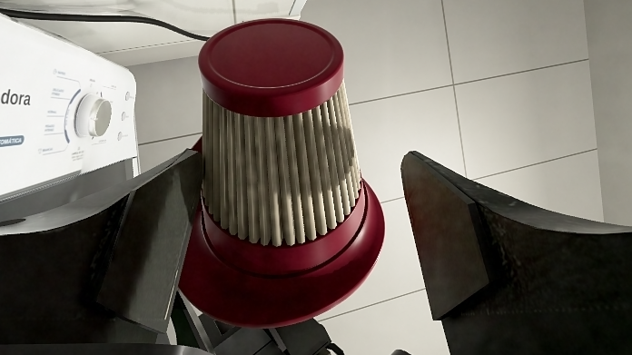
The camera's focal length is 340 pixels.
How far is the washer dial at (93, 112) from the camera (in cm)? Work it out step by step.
Real size ~ 5.5 cm
Endpoints: (92, 136), (94, 95)
Apparent size = sqrt((94 - 92)**2 + (136 - 95)**2) = 41 px
Depth = focal length * real size / apparent size = 340 * 5.5 / 41 = 45.6 cm
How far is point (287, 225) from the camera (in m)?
0.136
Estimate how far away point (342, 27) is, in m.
0.981
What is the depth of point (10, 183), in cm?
33.5
